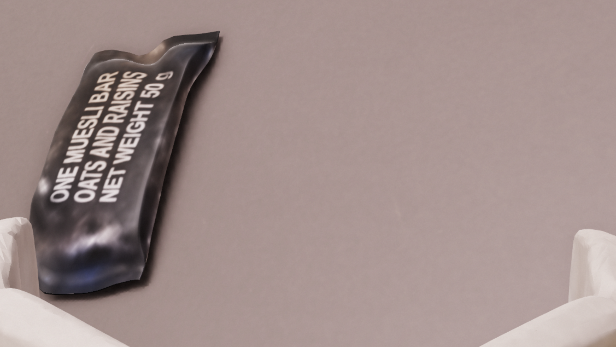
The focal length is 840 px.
From this vantage point, how far off is the black wrapped snack bar near (121, 165) (millimetres)? Answer: 316
between pixel (136, 33) and pixel (502, 198) which is further from camera Answer: pixel (136, 33)
How far does the camera sit from pixel (431, 238) (millimetres)? Answer: 265
whats closer to the camera pixel (135, 138) or pixel (46, 343) Answer: pixel (46, 343)
Quick one: depth of pixel (122, 177) (millimetres)? Answer: 312
